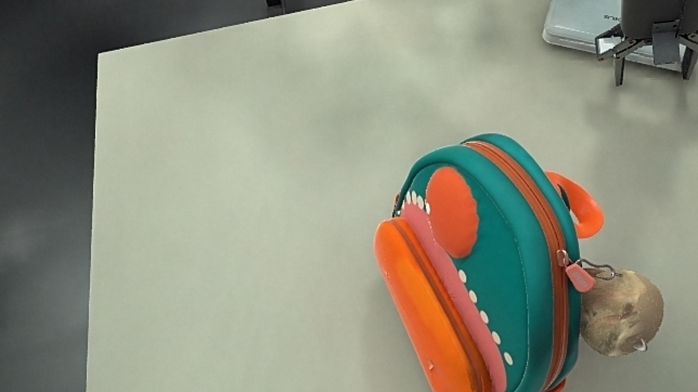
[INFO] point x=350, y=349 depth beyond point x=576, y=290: 23 cm
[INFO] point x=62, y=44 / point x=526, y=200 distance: 188 cm
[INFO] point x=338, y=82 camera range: 82 cm
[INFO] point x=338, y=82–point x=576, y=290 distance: 48 cm
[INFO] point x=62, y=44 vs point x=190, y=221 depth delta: 120 cm
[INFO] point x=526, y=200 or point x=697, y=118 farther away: point x=697, y=118
